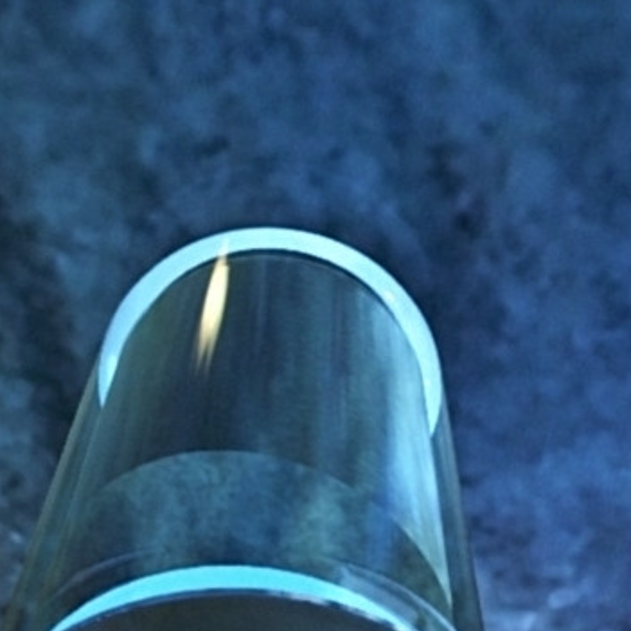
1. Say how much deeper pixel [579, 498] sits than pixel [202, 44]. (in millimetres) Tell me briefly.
Just about 32 mm.
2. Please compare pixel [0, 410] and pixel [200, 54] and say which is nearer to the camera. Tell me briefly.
Should be pixel [200, 54].
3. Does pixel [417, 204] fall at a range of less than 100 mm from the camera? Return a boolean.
False
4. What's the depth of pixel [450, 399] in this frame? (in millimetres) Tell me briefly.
Looks like 192 mm.
